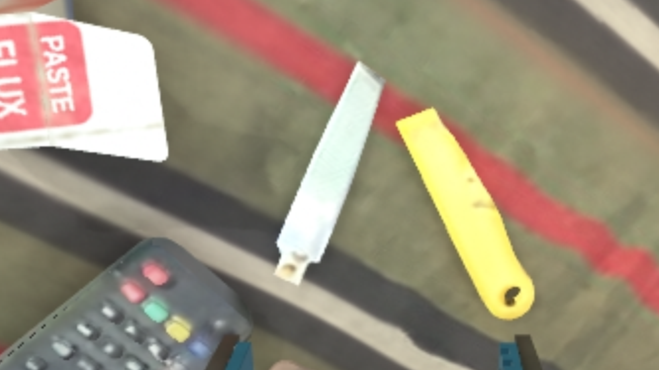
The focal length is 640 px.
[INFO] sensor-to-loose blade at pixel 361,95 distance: 7.8 in
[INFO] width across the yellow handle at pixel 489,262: 0.7 in
